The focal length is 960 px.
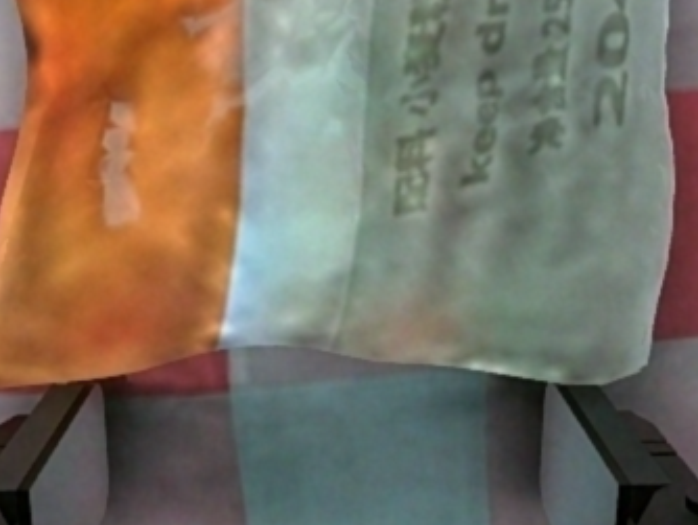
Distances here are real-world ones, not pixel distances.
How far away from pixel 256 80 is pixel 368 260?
2.9cm

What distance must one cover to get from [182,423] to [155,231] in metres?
0.041

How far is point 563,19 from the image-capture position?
11.9 cm

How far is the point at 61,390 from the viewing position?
143 mm

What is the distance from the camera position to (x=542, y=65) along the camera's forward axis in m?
0.121

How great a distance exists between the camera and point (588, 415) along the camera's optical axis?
0.444 feet

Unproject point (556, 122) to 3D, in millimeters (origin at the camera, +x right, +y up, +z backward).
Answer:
(27, 18, -122)

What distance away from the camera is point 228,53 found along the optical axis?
118 mm

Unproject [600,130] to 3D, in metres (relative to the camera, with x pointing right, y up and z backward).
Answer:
(0.033, 0.017, -0.124)

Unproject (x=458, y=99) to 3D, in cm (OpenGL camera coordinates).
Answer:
(1.4, 2.1, -12.3)

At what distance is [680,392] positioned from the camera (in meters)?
0.155

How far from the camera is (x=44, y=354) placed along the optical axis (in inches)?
5.44

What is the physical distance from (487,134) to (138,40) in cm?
4.6

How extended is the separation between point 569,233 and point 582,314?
0.014 meters

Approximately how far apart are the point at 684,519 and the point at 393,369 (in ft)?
0.187

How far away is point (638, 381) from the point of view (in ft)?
0.508

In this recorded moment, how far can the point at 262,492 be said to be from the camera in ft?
0.519
